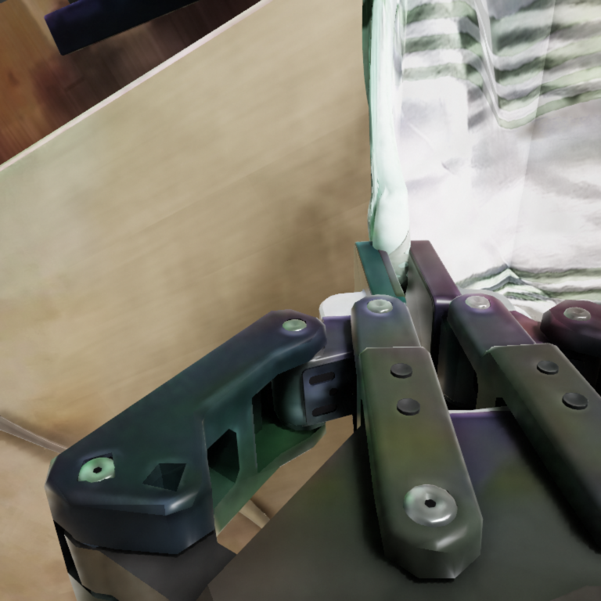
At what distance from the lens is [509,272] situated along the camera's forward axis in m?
0.32

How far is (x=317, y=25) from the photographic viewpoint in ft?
0.93

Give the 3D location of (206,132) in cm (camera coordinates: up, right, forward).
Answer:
(8.8, -4.9, 31.6)

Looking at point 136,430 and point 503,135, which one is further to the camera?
point 503,135

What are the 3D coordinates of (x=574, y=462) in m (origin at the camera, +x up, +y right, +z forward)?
(-0.021, 0.035, 0.077)

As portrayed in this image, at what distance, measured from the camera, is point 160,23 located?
3.861ft

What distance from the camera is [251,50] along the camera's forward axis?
29.3cm

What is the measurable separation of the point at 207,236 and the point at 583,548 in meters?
0.29

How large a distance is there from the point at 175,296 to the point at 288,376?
26.0 cm

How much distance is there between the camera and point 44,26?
121.7cm

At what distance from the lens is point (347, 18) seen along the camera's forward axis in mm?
280

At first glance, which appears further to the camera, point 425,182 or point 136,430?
point 425,182

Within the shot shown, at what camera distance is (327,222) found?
32.8cm

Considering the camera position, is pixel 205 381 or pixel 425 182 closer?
pixel 205 381

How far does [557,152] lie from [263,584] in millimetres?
270

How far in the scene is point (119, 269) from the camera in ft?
1.19
